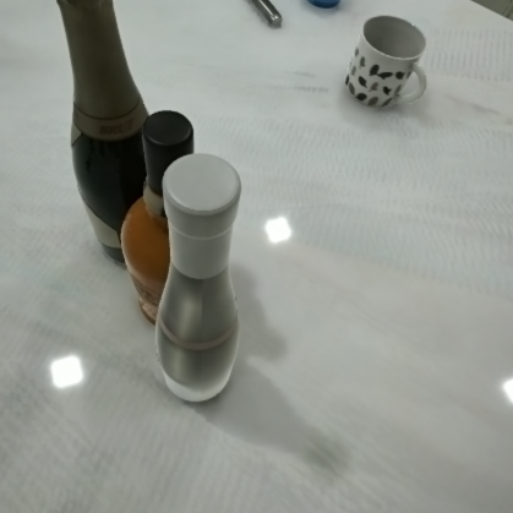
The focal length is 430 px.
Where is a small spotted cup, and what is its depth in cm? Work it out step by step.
Location: (380, 70)
Edges: (350, 61), (419, 61)
Size in pixels = 419 - 350 = 69 px
Real size: about 9.8 cm
Depth = focal length * real size / size in pixels = 430 * 9.8 / 69 = 61.1 cm
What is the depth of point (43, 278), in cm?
46.8
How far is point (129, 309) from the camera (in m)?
0.464
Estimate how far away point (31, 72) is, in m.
0.608
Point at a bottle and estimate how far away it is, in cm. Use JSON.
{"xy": [201, 252], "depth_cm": 19.6}
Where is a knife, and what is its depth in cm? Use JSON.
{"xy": [262, 3], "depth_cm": 72.3}
